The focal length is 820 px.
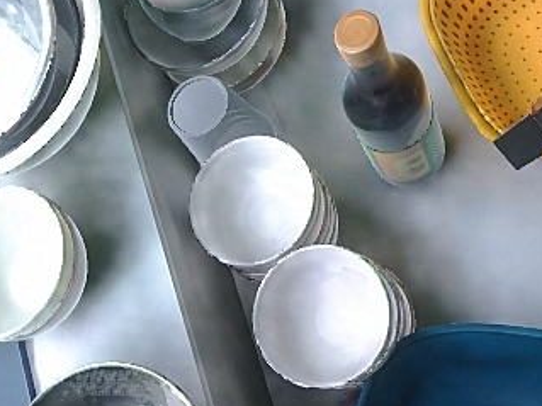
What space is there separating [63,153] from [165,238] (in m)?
0.12

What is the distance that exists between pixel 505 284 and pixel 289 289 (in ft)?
0.65

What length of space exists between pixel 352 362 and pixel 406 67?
0.772 feet

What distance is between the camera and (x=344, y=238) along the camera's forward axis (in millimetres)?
790

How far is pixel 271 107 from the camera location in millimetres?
858

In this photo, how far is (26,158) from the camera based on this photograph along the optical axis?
0.61 meters

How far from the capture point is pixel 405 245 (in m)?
0.77

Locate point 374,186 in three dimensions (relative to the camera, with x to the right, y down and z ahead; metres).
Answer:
(0.099, -0.015, 0.797)

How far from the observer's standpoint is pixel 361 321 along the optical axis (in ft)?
2.21

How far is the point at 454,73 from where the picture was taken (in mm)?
709

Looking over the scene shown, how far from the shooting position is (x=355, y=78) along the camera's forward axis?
0.62m

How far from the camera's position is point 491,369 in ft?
2.26

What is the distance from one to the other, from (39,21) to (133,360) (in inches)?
11.60

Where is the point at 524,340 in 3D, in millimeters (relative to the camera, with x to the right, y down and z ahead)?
(193, 106, 629)

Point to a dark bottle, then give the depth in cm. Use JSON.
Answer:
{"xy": [395, 84], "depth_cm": 63.3}
